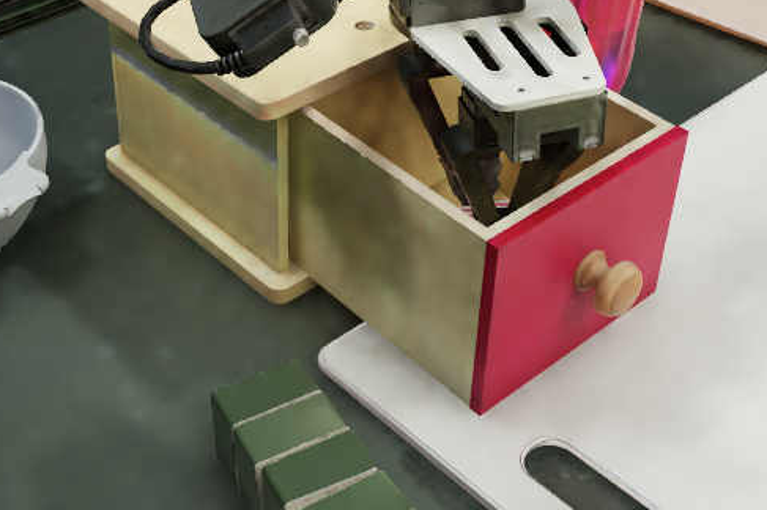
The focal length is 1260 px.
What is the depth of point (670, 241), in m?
0.60
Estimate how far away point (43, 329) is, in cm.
55.8
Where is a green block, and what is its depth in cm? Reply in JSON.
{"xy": [298, 430], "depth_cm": 45.9}
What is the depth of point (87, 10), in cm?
80.3
